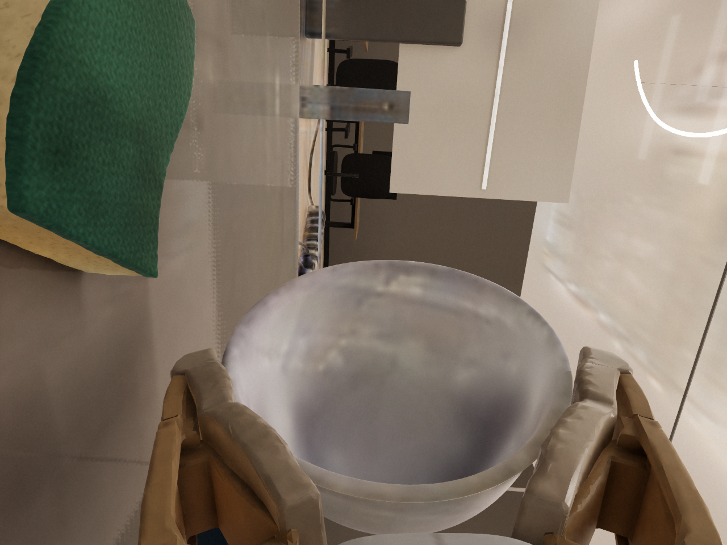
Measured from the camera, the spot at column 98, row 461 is 193 millimeters away.
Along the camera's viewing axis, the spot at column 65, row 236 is 124 millimeters out.
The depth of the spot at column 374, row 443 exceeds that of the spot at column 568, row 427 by 108 millimeters.
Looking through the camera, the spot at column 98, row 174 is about 133 millimeters away.
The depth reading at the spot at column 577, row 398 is 123 millimeters.
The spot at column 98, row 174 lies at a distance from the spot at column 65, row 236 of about 21 millimeters.
